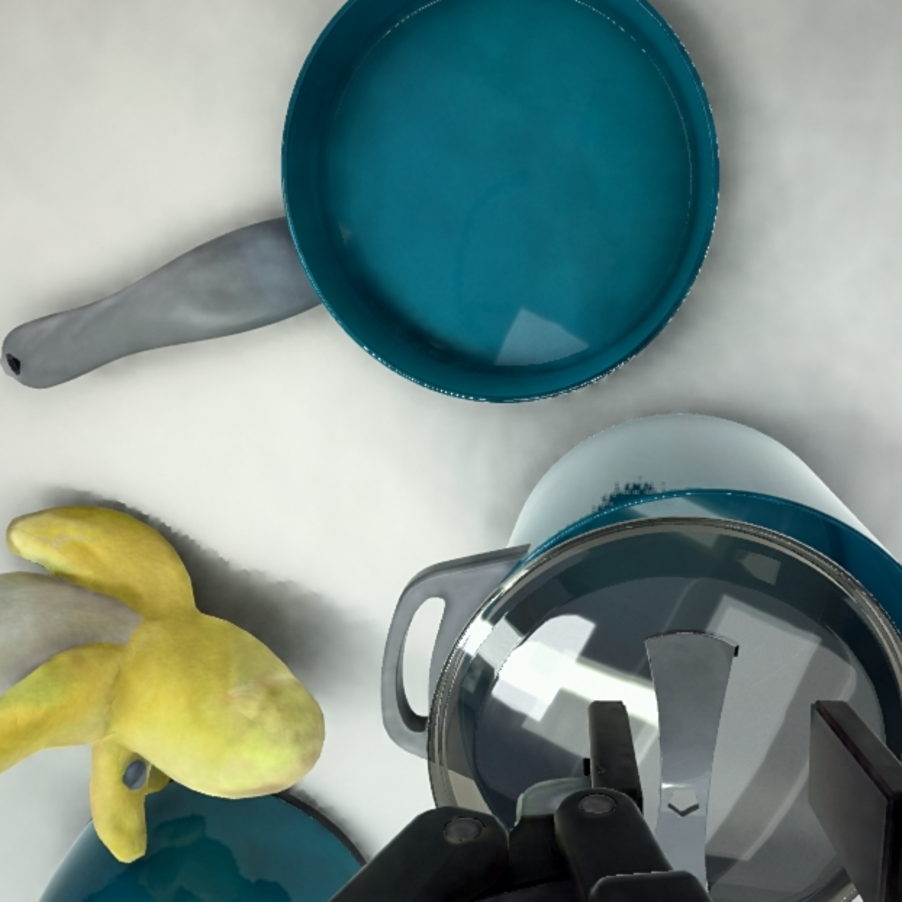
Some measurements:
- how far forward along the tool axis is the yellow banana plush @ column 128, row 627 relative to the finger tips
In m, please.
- 0.08 metres
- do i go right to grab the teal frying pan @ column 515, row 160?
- no
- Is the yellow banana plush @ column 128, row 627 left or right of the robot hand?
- left
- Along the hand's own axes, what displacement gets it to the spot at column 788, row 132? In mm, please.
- 32 millimetres right; 136 millimetres up; 82 millimetres forward
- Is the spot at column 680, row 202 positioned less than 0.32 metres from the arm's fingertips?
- yes
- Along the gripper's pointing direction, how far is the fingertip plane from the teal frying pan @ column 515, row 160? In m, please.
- 0.08 metres
